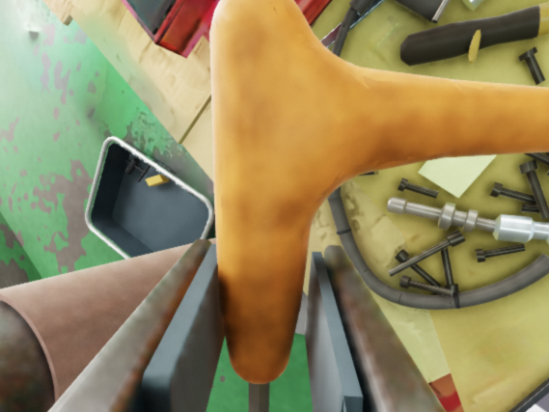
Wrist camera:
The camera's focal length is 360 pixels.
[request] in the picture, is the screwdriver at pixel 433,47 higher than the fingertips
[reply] yes
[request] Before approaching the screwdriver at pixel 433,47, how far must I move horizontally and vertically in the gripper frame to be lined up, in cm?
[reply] 11.6 right, 8.1 up
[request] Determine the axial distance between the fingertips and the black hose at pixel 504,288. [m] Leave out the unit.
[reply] 0.194
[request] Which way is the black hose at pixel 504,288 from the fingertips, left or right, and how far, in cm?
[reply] 18.1 right
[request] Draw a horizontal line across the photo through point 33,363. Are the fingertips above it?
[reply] yes
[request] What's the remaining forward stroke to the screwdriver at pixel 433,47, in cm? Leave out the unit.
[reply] 24.4
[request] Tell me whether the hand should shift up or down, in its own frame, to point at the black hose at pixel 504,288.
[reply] down
